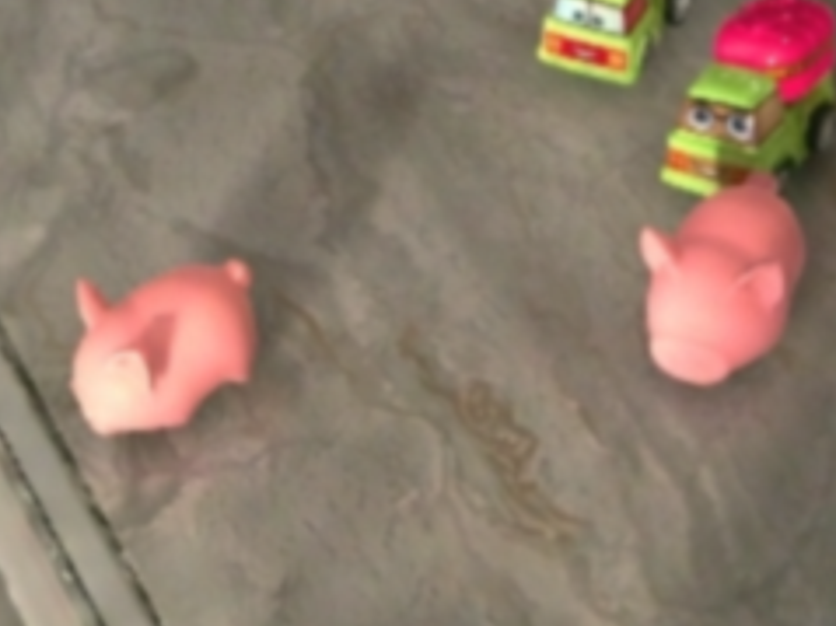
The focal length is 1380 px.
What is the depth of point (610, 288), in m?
0.34
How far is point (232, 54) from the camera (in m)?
0.42
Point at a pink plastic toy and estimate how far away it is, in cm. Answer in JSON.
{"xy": [729, 246], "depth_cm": 30.0}
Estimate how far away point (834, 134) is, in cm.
35.3
